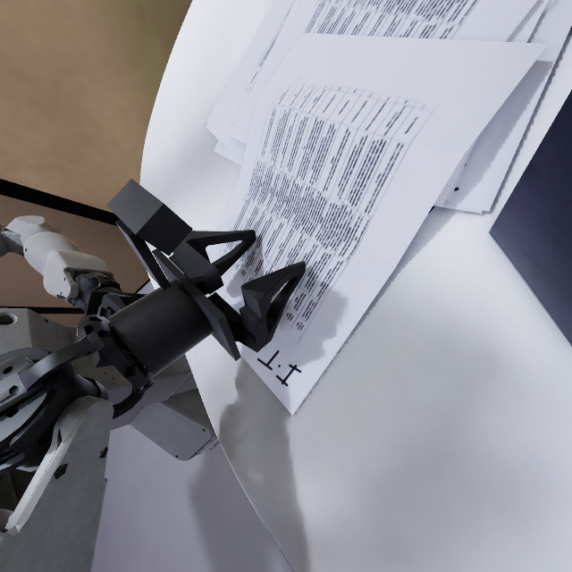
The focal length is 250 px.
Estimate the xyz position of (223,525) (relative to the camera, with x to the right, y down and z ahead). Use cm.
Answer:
(-29.6, 114.2, 119.5)

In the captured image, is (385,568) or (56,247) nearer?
(385,568)

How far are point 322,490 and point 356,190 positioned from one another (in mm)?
261

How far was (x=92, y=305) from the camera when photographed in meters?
0.413

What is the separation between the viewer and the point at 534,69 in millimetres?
167

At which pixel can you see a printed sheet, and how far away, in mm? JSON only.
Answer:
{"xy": [290, 20], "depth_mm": 279}

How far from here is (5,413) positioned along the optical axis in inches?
5.35

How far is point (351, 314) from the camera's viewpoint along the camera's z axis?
0.715 feet

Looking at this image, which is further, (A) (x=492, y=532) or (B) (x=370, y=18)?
(B) (x=370, y=18)

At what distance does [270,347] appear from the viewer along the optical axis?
0.263 meters

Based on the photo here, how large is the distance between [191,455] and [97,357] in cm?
63.1

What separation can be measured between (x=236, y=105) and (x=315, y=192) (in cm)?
19.3

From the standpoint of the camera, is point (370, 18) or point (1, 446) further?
point (370, 18)

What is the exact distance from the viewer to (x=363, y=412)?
0.208m

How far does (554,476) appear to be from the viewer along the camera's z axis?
0.147 m

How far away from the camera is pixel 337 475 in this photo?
21.5cm

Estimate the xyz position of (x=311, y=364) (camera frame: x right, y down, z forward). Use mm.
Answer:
(24, 73, 235)

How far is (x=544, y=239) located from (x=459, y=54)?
15.8cm
